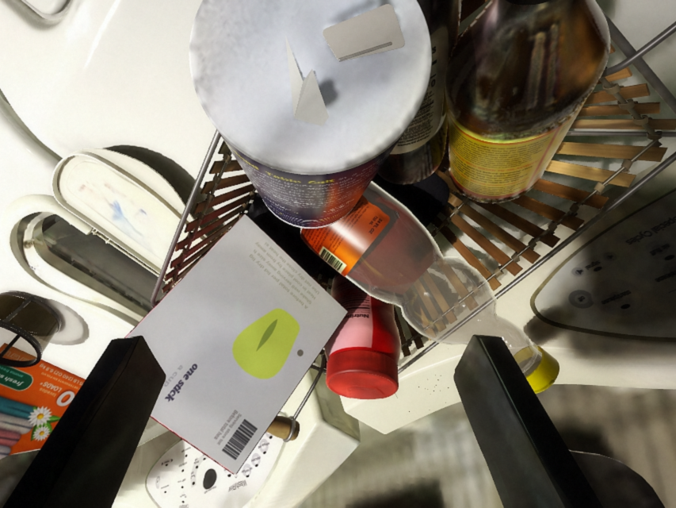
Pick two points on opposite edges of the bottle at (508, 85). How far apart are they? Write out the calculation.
True size ≈ 7.3 cm
Edges: (452, 51), (572, 123)
Apparent size = √((572 − 452)² + (123 − 51)²) = 140 px
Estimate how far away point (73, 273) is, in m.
0.374
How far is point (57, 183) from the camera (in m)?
0.288
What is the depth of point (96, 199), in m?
0.298
